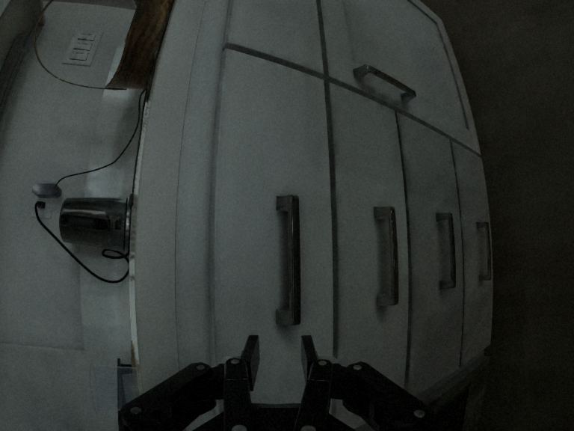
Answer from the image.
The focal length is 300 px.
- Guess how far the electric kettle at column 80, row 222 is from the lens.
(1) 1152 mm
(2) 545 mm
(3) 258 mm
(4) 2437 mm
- (2) 545 mm
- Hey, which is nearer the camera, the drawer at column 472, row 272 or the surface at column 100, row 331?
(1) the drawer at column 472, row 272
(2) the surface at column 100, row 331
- (1) the drawer at column 472, row 272
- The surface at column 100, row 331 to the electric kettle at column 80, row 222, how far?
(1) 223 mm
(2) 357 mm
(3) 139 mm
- (2) 357 mm
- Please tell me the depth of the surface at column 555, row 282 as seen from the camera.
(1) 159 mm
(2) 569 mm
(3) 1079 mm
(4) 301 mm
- (2) 569 mm
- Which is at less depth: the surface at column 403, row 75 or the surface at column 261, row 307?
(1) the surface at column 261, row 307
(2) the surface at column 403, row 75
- (1) the surface at column 261, row 307
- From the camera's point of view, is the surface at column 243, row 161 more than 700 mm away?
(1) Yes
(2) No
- (2) No
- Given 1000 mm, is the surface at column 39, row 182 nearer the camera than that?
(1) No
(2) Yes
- (2) Yes
